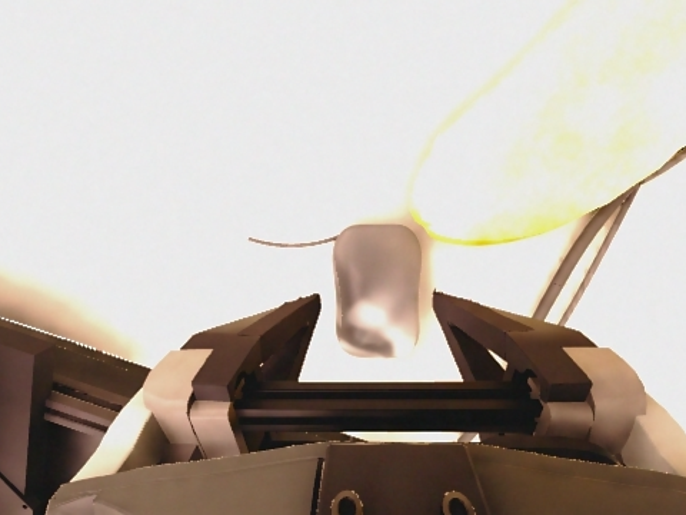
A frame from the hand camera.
### Could a parallel gripper set to 1 inch close around the mouse? Return a boolean.
False

### Give me a length estimate for the mouse.
The overall length of the mouse works out to 3.6 inches.

### Range to the mouse?
By my estimate, the mouse is 6.4 inches from the camera.

